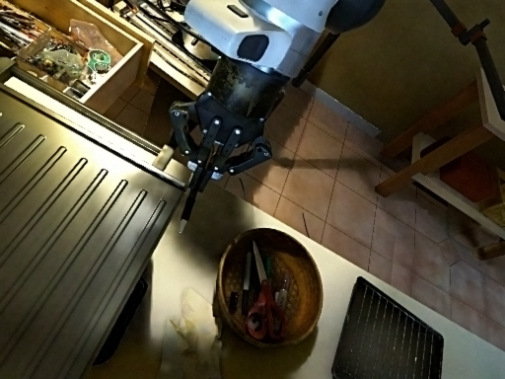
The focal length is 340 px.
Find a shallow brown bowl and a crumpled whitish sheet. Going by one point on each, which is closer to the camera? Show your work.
Shallow brown bowl: at (273, 241), depth ≈ 79.3 cm
Crumpled whitish sheet: at (194, 349), depth ≈ 63.0 cm
Depths: 63.0 < 79.3
Answer: crumpled whitish sheet
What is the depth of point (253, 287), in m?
0.737
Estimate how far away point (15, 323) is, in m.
0.339
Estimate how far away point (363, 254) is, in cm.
219.9
